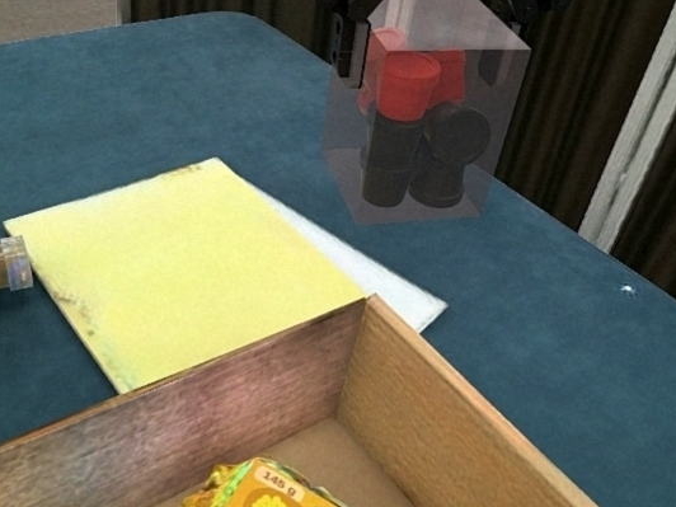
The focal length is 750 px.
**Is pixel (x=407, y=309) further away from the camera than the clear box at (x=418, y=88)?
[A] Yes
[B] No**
[A]

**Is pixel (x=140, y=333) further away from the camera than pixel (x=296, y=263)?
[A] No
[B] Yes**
[A]

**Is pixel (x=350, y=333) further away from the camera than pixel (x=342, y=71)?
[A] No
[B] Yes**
[B]

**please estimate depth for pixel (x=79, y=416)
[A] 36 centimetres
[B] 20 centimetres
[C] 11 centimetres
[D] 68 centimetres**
[A]

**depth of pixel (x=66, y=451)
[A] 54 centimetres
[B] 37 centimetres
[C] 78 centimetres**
[B]

